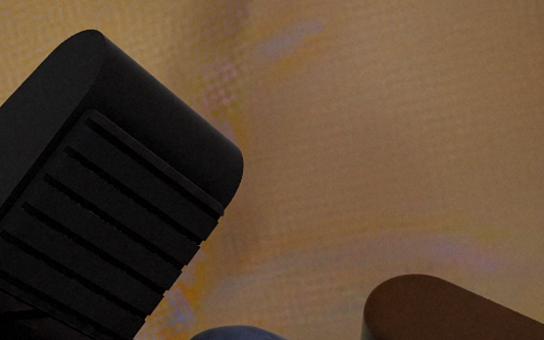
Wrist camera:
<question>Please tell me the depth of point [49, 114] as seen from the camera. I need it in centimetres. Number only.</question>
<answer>9.4</answer>
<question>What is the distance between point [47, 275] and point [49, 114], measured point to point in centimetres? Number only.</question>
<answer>1.6</answer>
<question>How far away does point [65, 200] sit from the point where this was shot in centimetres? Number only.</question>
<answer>9.1</answer>
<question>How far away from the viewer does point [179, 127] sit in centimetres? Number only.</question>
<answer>10.0</answer>
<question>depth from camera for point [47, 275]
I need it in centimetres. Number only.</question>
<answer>9.3</answer>
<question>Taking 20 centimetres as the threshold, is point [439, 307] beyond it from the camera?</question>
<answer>no</answer>
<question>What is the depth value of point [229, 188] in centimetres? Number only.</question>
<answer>10.5</answer>
